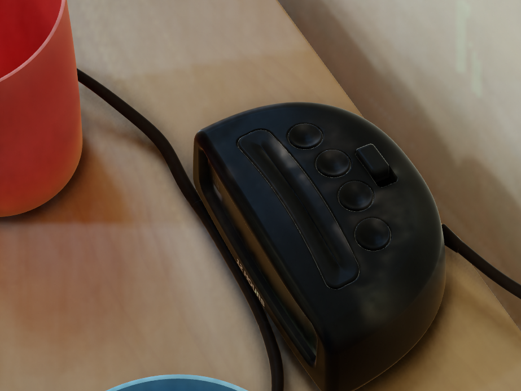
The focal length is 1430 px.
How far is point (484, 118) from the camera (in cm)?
48.7
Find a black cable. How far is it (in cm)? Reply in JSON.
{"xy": [248, 295], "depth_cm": 48.0}
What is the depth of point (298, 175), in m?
0.464
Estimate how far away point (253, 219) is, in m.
0.455
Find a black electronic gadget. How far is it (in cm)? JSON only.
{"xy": [303, 206], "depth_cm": 45.8}
